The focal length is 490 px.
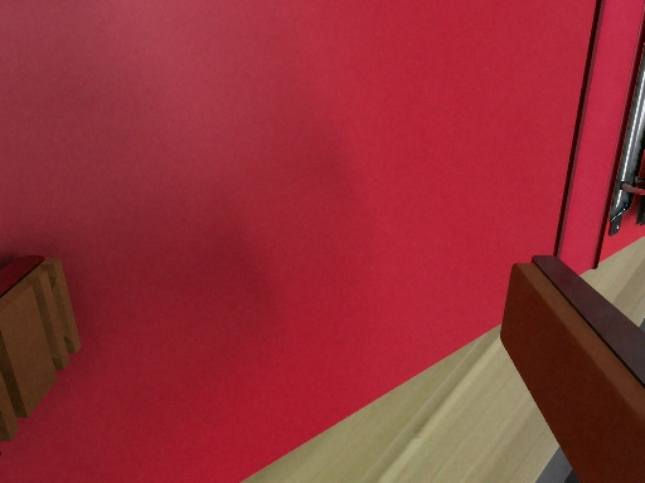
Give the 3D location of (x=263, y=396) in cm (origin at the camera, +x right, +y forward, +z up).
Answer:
(-1.5, 12.8, -4.0)

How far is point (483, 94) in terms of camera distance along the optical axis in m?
0.154

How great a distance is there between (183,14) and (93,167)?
0.032 metres

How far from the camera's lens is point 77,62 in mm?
80

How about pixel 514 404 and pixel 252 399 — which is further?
pixel 514 404

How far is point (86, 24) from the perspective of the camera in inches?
3.13

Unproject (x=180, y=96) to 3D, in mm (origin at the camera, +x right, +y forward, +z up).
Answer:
(-27, 93, 27)

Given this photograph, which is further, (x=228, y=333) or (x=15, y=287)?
(x=228, y=333)

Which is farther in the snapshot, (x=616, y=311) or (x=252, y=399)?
(x=252, y=399)

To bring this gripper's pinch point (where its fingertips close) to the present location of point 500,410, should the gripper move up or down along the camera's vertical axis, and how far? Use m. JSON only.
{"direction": "down", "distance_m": 0.073}

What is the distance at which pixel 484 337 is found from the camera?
0.688 ft

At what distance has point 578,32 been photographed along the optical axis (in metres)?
0.182

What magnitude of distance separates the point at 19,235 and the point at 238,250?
4.3cm

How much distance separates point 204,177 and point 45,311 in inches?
1.60

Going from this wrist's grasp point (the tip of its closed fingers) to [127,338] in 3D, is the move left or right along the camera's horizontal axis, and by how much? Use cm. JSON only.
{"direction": "left", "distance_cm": 3.4}

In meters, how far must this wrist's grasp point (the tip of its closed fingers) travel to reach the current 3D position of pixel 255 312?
0.042

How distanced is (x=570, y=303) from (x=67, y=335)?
2.88 inches

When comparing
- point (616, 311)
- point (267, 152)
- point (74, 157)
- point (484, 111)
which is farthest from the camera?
point (484, 111)

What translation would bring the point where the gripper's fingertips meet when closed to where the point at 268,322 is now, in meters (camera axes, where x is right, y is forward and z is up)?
(-0.008, 0.044, -0.011)

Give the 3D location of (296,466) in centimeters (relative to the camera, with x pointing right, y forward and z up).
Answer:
(-0.8, 15.3, -6.9)

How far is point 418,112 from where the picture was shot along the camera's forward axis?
13.7cm

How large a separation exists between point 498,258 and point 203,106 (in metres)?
0.134

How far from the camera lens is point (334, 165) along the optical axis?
0.122 m

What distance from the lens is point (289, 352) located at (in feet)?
0.425

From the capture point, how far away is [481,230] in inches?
6.91

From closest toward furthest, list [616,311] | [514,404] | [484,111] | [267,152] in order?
1. [616,311]
2. [267,152]
3. [484,111]
4. [514,404]

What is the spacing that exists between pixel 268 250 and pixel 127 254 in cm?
3.3
